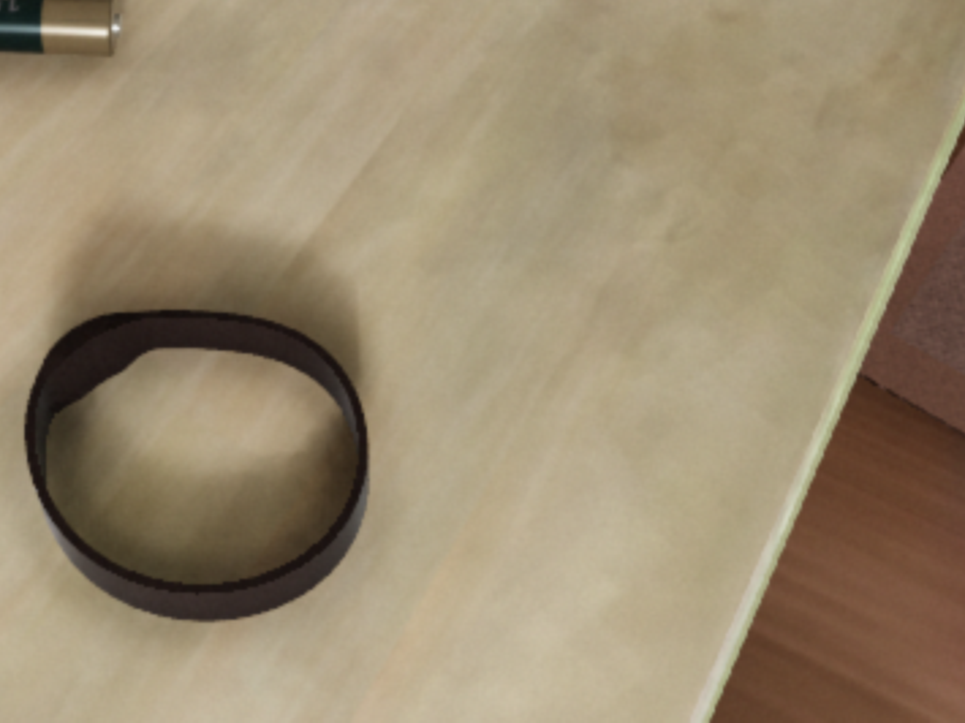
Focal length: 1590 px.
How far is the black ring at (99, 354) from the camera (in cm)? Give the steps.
Actual size: about 6.0 cm
Opposite edges: (27, 466), (369, 466)
Size in the image = 369 - 27 = 342 px
Depth = focal length * actual size / size in the image = 1590 * 6.0 / 342 = 27.9 cm
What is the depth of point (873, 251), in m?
0.34
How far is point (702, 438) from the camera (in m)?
0.31
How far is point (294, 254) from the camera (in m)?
0.33
